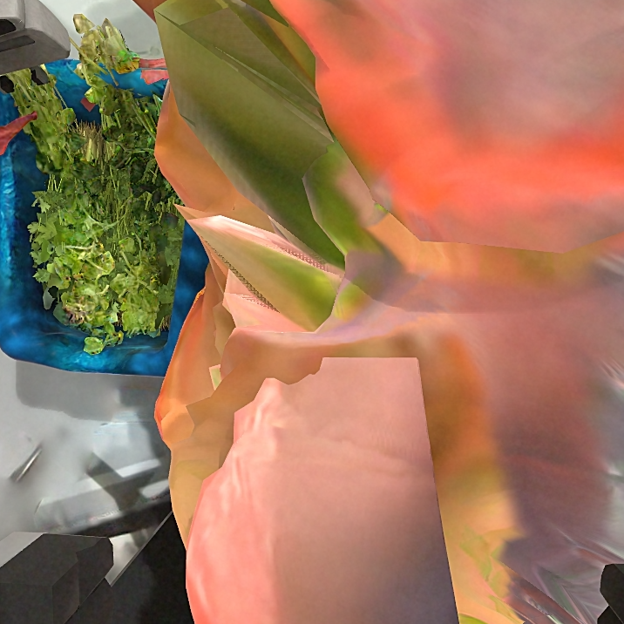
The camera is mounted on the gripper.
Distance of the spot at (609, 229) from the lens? 12.2 centimeters
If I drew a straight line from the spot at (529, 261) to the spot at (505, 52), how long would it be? 5.6 centimeters
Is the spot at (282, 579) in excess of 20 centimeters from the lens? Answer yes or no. No
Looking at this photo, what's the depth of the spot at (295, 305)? 16.1 centimeters
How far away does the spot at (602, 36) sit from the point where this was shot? 11.8 centimeters
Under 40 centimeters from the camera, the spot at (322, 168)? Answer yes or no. Yes
